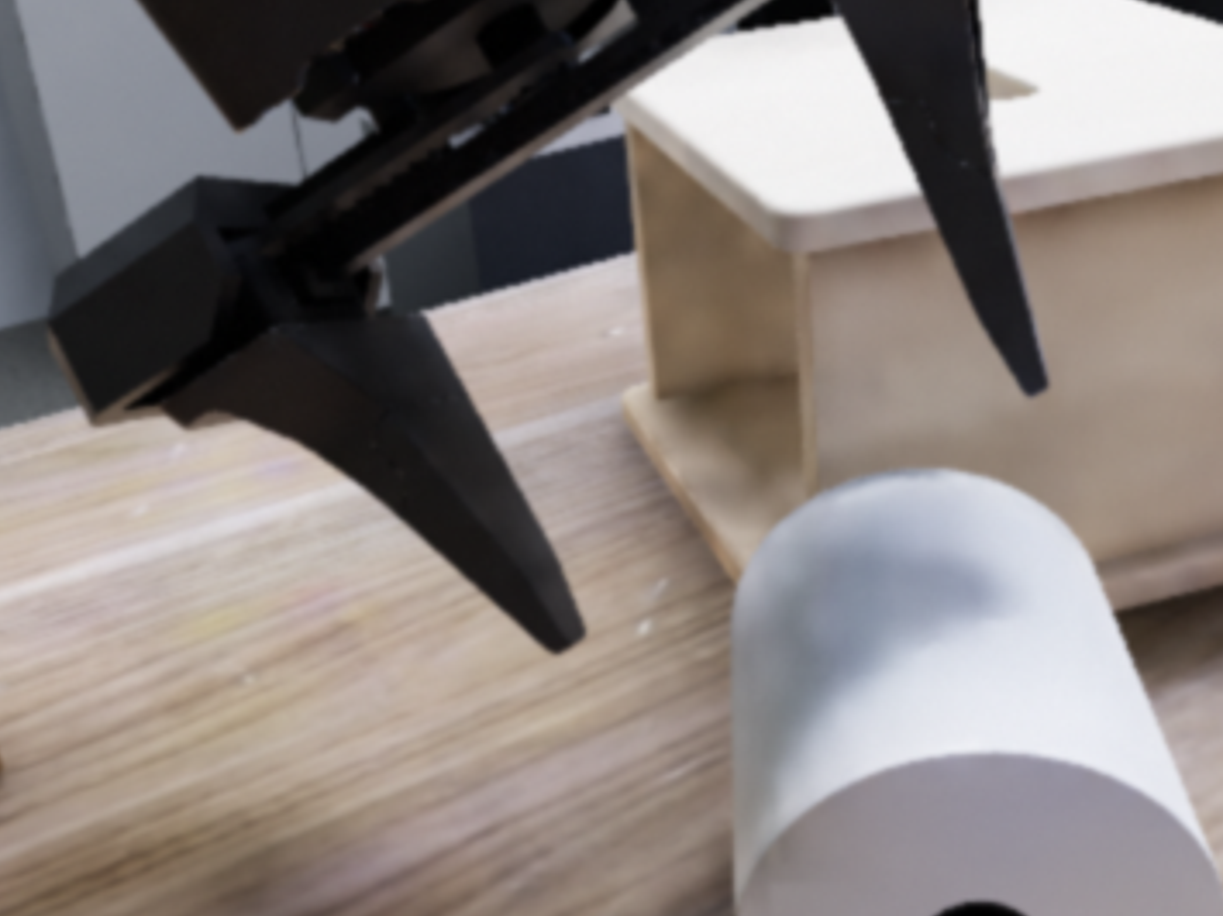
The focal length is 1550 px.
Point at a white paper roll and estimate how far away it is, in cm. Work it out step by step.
Position in the image: (1059, 897)
Endpoints: (734, 885), (1153, 714)
Span in the image = √((1153 - 734)² + (885 - 714)²) = 453 px
True span ≈ 6.9 cm
Depth = focal length × true span / span in the image = 1550 × 6.9 / 453 = 23.6 cm
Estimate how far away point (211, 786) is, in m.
0.330
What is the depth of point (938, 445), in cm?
33.4
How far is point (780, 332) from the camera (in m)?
0.459
